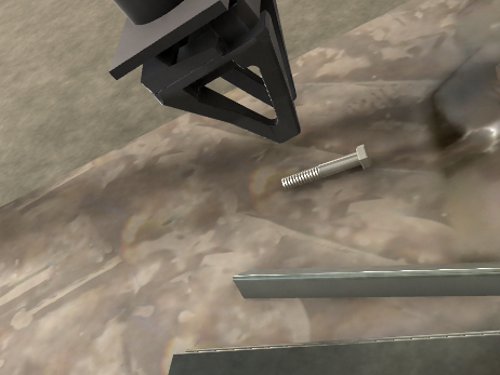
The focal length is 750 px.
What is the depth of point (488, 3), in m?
0.517
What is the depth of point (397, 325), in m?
0.360
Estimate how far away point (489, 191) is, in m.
0.396
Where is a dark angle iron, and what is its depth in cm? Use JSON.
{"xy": [354, 279], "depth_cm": 37.0}
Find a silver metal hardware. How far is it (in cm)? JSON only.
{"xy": [304, 175], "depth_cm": 45.4}
